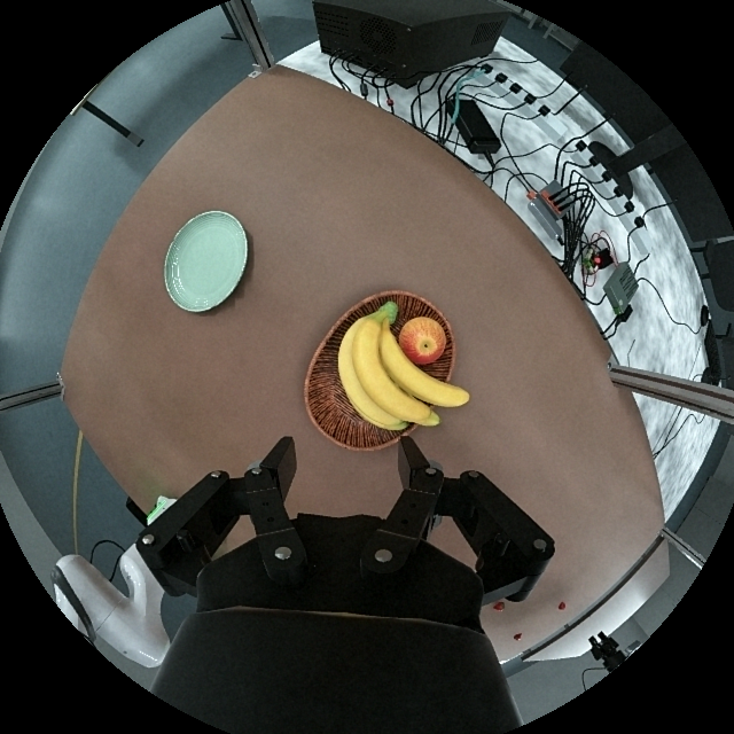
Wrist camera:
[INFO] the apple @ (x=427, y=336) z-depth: 15 in
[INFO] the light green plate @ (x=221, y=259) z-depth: 17 in
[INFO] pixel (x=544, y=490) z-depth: 20 in
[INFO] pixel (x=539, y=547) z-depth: 2 in
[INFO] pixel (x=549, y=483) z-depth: 20 in
